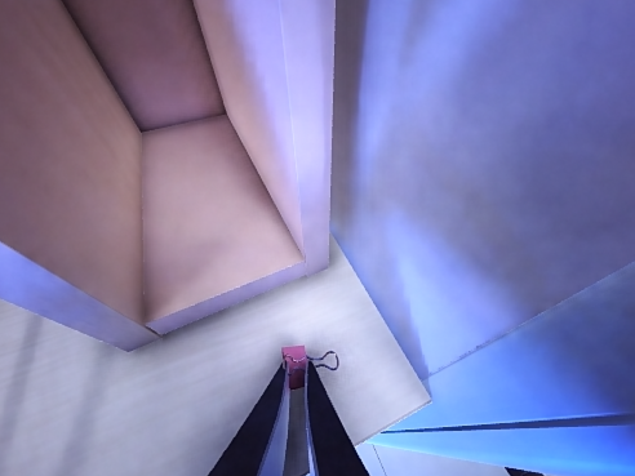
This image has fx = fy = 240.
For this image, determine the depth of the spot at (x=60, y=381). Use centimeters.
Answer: Around 11.0 cm
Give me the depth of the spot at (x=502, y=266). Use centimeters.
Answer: Around 5.6 cm
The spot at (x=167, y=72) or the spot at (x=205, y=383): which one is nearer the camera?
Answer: The spot at (x=205, y=383)
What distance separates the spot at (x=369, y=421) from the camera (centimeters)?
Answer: Around 10.0 cm
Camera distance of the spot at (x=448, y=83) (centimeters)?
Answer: Around 5.5 cm
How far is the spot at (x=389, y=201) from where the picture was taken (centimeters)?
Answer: Around 9.1 cm
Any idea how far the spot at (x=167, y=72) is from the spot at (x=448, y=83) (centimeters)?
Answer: Around 23.8 cm
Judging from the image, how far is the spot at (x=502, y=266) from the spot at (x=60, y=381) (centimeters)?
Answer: Around 18.1 cm
